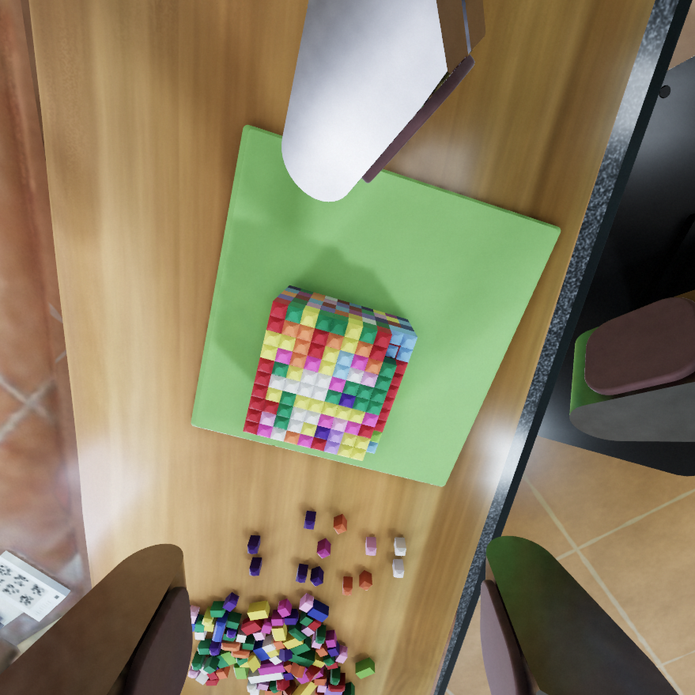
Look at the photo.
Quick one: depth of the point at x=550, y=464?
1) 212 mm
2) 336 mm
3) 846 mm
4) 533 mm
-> 3
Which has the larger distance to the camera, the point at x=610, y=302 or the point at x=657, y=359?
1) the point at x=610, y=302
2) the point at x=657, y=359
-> 1
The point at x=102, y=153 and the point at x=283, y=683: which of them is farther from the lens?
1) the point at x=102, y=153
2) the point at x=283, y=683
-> 2
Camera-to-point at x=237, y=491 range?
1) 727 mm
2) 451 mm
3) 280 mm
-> 3
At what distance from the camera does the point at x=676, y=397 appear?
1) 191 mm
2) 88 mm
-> 2
